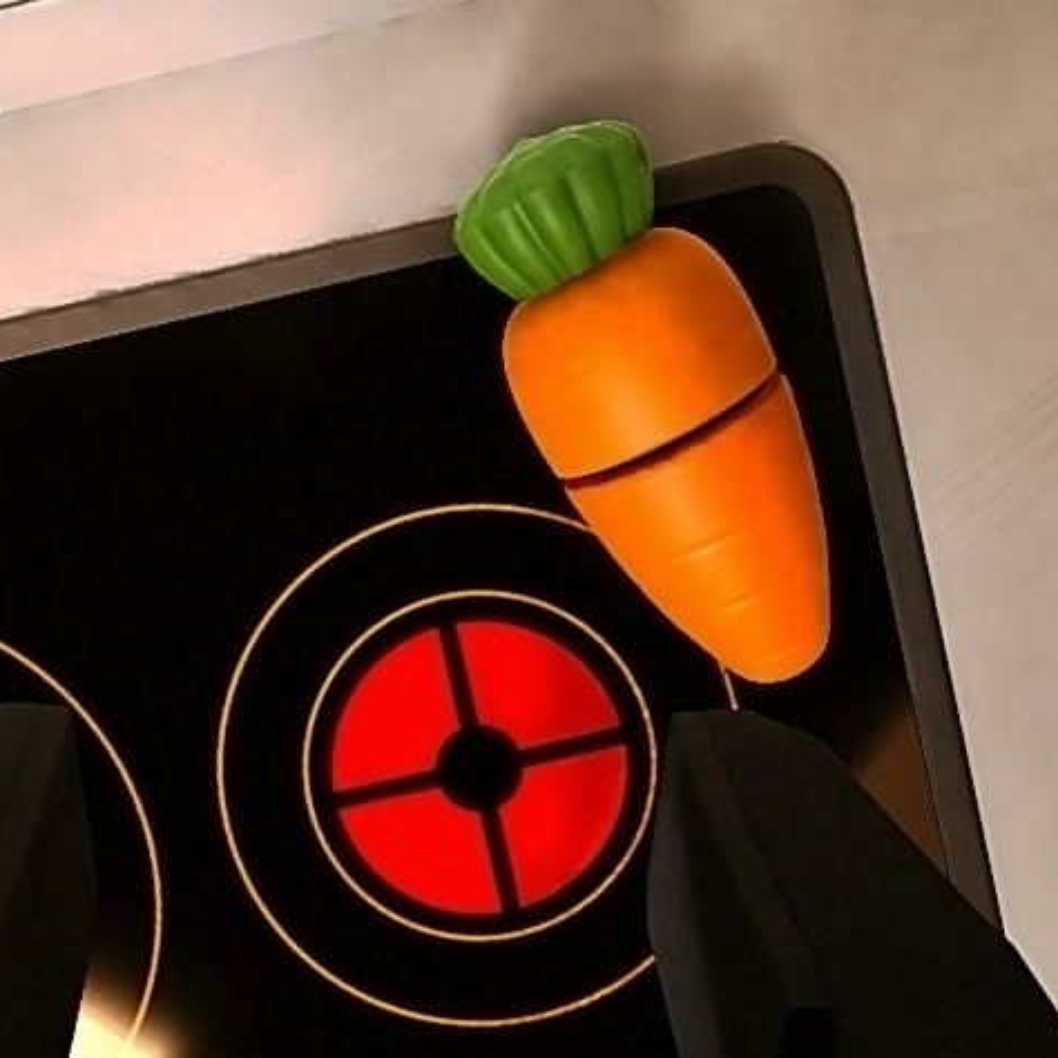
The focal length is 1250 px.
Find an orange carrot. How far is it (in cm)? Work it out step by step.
Position in the image: (753, 568)
Endpoints: (645, 595), (821, 504)
Size in pixels = sqrt((821 - 645)**2 + (595 - 504)**2) = 198 px
Actual size ~ 2.9 cm
Depth = focal length * actual size / size in pixels = 1250 * 2.9 / 198 = 18.3 cm
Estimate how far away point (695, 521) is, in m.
0.181
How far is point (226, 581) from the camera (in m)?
0.214
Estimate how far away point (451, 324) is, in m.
0.212
